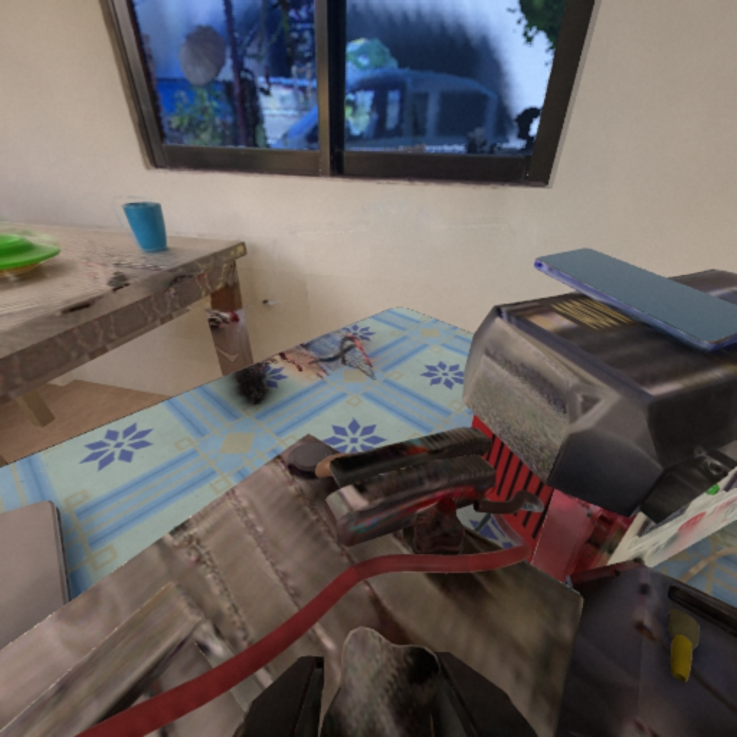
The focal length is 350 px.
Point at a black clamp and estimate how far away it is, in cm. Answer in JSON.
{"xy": [403, 478], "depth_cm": 12.8}
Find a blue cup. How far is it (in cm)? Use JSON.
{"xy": [151, 218], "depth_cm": 93.9}
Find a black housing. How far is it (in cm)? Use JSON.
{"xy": [599, 379], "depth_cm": 20.7}
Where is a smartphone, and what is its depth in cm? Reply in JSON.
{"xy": [688, 314], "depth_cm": 26.2}
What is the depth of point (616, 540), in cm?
23.7
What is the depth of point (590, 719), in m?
0.133
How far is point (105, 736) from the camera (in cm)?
6.2
